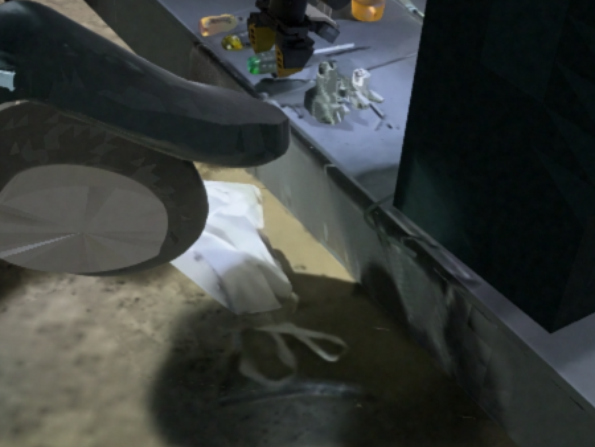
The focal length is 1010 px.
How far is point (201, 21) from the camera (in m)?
1.67
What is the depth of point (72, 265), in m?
1.35
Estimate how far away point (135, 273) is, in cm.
142.3
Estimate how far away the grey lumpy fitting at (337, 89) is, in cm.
156.3
